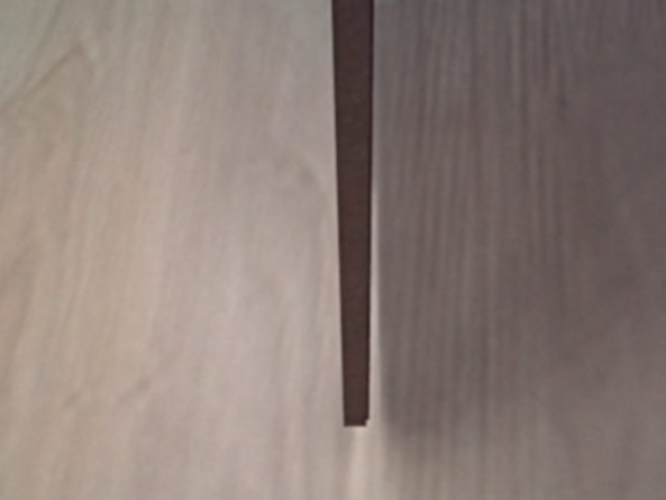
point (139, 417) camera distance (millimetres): 209
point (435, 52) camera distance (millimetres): 254
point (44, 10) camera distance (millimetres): 298
